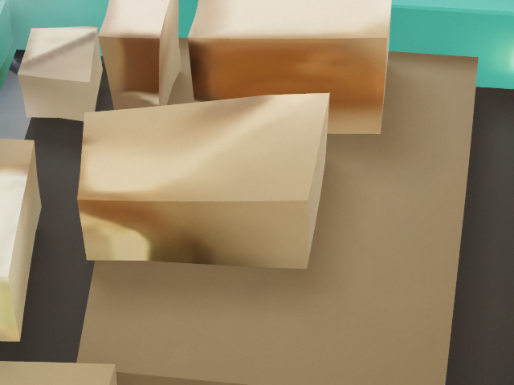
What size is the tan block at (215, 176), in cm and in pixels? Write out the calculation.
True size ≈ 10.4 cm
Edges: (80, 170), (321, 181)
Size in the image = sqrt((321 - 80)^2 + (181 - 170)^2) = 241 px
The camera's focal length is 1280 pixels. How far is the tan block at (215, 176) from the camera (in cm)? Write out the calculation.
Depth = focal length * true size / size in the image = 1280 * 10.4 / 241 = 55.2 cm
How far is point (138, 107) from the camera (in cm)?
63.3
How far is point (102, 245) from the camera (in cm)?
55.0
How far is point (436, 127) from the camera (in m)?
0.641
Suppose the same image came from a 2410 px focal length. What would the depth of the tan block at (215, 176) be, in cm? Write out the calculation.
Depth = focal length * true size / size in the image = 2410 * 10.4 / 241 = 104.0 cm
